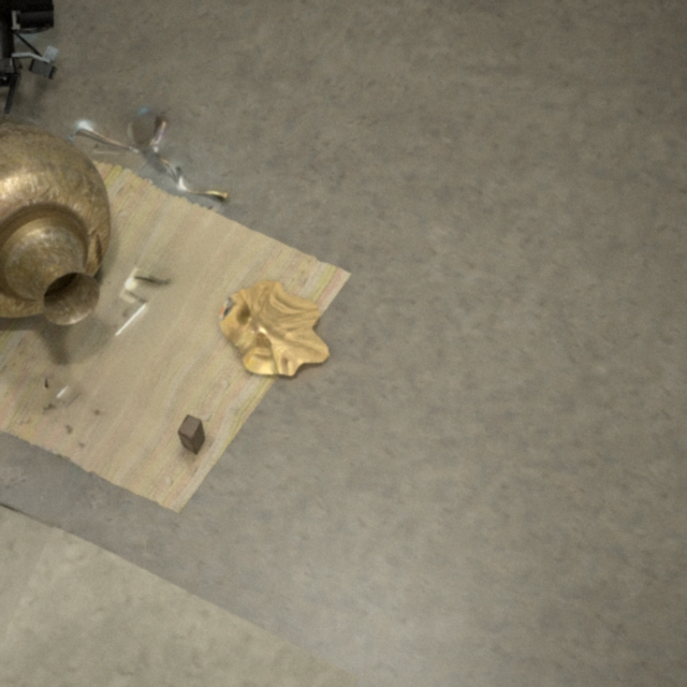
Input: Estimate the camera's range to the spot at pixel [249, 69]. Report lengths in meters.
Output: 4.31 m.
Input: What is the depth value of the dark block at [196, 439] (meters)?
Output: 3.87 m.
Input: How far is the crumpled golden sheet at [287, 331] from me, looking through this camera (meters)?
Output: 3.96 m.
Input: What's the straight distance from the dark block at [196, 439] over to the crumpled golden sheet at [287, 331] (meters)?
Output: 0.25 m.
